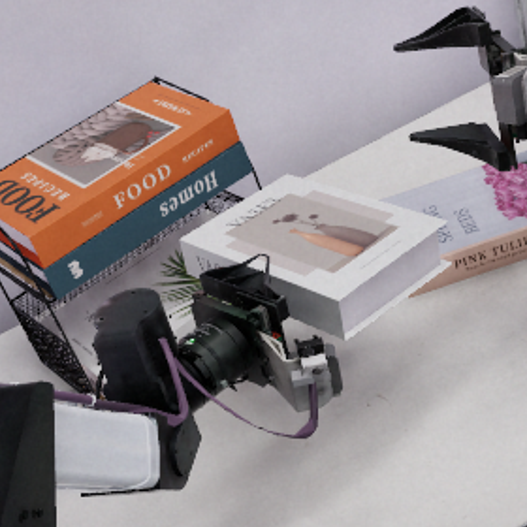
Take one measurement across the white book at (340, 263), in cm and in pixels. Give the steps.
True size: about 23.3 cm
Endpoints: (204, 223), (419, 287)
Size in pixels = sqrt((419 - 204)^2 + (287 - 223)^2) = 224 px
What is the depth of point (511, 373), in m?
1.168
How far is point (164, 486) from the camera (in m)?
0.852
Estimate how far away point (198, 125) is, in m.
1.261
